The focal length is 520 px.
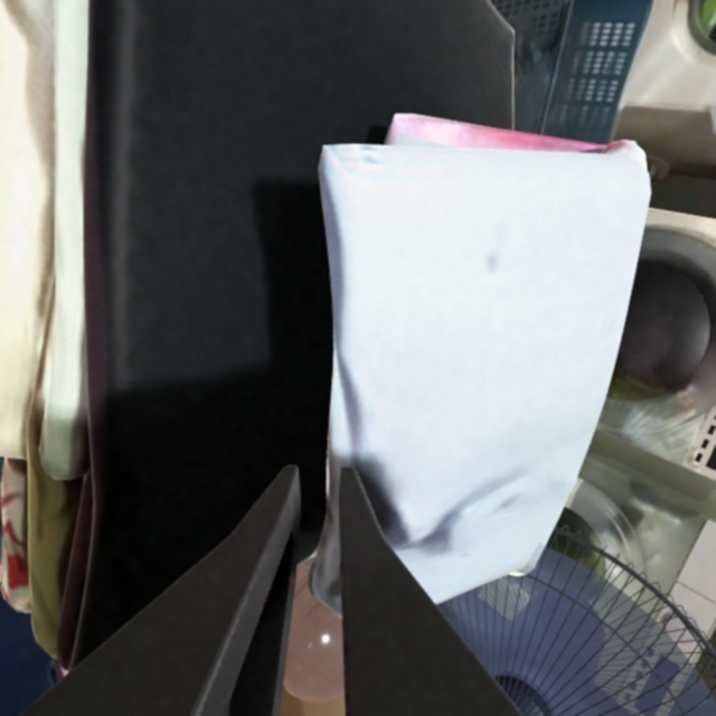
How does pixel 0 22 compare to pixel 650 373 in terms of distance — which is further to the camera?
pixel 650 373

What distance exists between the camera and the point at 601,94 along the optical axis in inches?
53.10

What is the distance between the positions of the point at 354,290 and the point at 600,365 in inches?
2.81

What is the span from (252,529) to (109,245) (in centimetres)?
11.7

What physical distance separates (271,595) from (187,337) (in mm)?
108

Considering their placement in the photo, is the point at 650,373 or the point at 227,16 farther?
the point at 650,373

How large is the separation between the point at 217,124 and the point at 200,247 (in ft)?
0.137

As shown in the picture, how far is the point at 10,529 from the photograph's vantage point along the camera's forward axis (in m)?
0.237

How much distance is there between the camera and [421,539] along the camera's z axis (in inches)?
5.97

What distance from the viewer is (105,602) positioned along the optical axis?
0.632 feet

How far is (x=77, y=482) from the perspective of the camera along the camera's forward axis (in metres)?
0.211

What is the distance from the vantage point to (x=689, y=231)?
134.4 cm

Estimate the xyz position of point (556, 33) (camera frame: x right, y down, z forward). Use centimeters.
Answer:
(39.6, -64.8, 103.5)

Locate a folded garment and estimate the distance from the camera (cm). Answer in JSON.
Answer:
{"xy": [483, 446], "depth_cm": 13.7}

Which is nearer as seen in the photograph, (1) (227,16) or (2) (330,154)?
(2) (330,154)

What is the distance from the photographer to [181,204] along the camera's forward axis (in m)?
0.176

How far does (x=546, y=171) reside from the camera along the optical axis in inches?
4.19

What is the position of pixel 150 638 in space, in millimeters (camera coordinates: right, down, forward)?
(-26, 35, 66)
